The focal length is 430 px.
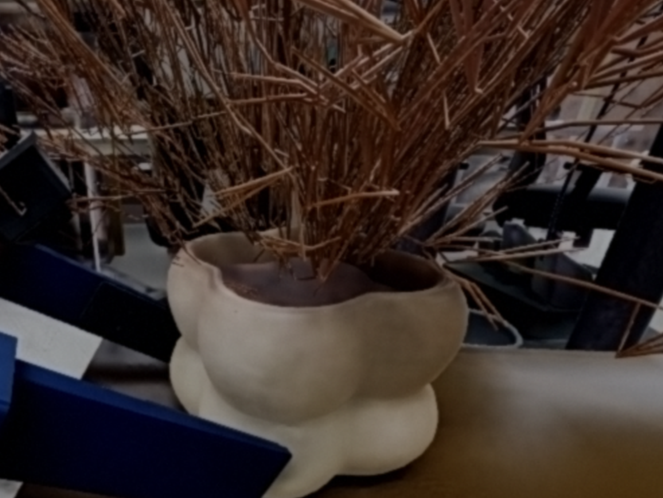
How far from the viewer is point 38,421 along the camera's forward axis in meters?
0.073

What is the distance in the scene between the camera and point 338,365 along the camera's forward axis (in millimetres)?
127

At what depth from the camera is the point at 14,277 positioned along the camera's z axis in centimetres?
14.3

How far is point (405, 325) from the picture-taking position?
0.141 metres

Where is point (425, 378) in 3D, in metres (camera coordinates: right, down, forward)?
(0.027, 0.045, 0.154)

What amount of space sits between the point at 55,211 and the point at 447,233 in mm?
1745

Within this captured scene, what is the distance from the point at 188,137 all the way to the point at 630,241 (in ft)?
1.474

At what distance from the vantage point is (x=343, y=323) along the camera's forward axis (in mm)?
127

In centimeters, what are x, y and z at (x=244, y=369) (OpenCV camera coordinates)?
(-2.7, 3.5, 11.9)

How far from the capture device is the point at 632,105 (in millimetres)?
118

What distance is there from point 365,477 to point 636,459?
116mm

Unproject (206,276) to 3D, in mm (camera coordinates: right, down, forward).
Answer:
(-46, 10, 146)

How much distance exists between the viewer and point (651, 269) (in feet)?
1.631

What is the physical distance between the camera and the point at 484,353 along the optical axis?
0.291 metres

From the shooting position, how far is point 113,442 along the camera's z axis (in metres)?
0.086
